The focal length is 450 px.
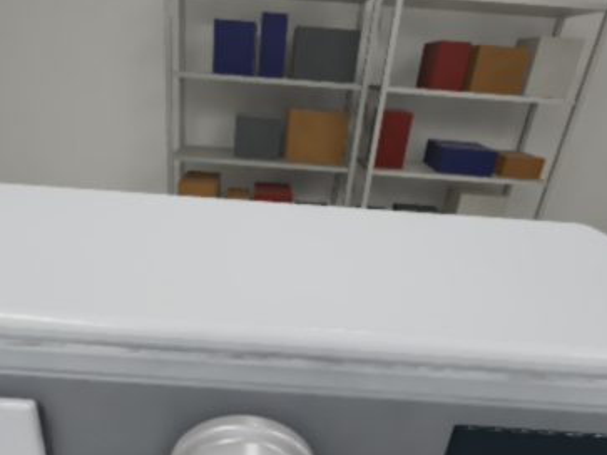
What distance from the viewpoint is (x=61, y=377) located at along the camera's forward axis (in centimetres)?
12.4

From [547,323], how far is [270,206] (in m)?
0.14

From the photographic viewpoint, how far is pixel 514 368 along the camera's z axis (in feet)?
0.45

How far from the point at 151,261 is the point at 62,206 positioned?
3.26 inches

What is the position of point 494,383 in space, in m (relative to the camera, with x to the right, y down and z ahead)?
(0.057, 0.049, 0.140)

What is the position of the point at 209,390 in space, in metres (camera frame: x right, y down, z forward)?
(-0.029, 0.050, 0.129)

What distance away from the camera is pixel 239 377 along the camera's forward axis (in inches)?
5.20

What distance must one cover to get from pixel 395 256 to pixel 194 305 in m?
0.09

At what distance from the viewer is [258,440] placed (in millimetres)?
128

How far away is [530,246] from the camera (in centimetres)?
22.7

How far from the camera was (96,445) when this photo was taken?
0.13 m

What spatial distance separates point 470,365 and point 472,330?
0.038ft

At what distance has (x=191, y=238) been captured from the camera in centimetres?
19.0

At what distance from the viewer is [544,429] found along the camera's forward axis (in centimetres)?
14.3

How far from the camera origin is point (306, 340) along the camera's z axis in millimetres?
128

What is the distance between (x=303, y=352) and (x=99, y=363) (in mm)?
62

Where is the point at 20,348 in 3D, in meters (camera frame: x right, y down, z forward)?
(-0.086, 0.037, 0.123)
